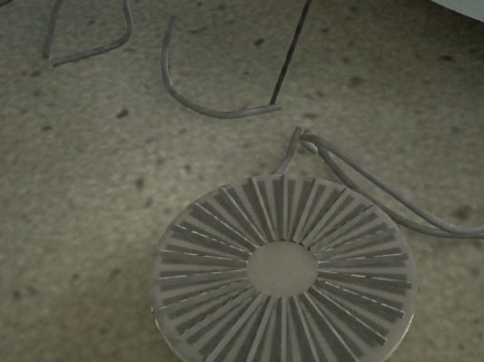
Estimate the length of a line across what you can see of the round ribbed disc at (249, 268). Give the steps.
True size ≈ 14.9 cm
Opposite edges: (149, 268), (416, 268)
Apparent size = 416 − 149 = 267 px
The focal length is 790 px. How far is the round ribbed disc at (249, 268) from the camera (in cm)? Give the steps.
Depth = focal length × true size / apparent size = 790 × 14.9 / 267 = 44.1 cm
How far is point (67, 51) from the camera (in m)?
0.676
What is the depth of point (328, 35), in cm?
68.4
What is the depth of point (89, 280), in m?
0.510
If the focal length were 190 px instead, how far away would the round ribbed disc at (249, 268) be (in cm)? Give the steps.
Depth = focal length × true size / apparent size = 190 × 14.9 / 267 = 10.6 cm
